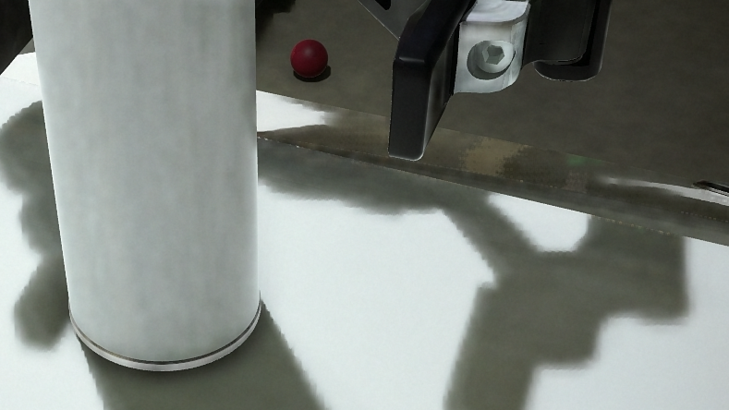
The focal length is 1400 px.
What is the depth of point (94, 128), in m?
0.25
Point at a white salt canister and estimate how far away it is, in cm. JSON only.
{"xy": [176, 66], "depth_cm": 24.1}
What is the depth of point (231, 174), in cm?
26.4
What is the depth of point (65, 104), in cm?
25.2
